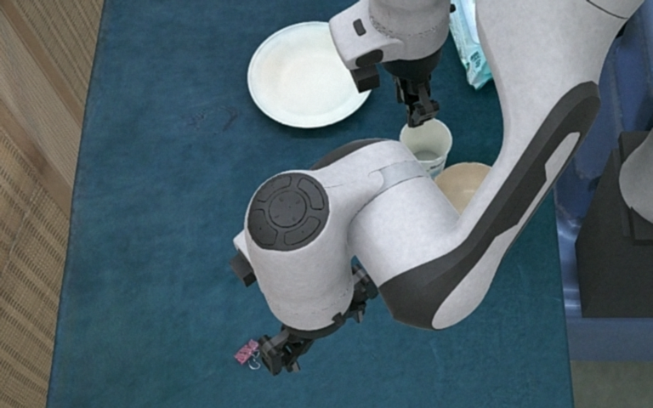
Question: Pixel x=212, y=365 and pixel x=261, y=36: which one is nearer to the camera?
A) pixel x=261, y=36
B) pixel x=212, y=365
Answer: B

Question: Estimate how far pixel x=143, y=81 lies from the pink binder clip @ x=252, y=347 in the physical scene.
A) 0.72 m
B) 0.49 m
Answer: B

Question: Let me know the depth of pixel x=25, y=161.
A) 2.81 m
B) 0.30 m
C) 1.34 m
D) 0.64 m
Answer: C

Question: Between pixel x=212, y=365 and pixel x=261, y=36, how far is it?
A) 2.96 m
B) 1.68 m
C) 0.96 m
D) 0.55 m
Answer: D

